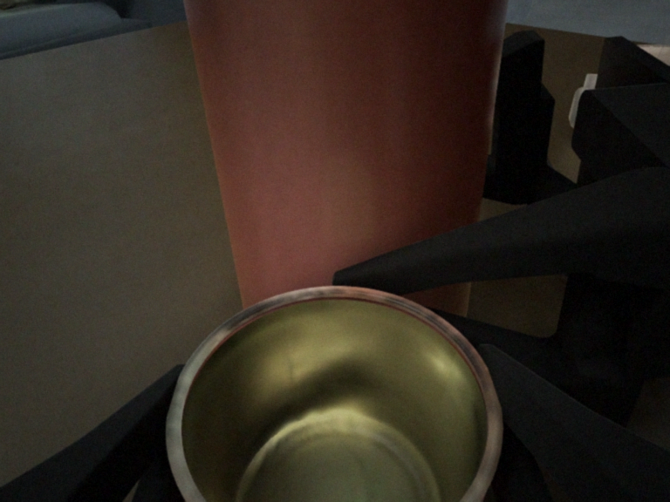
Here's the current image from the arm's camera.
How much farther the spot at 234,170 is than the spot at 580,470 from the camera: 62 mm.
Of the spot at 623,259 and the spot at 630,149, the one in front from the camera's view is the spot at 623,259.
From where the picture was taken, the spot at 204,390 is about 108 mm away.
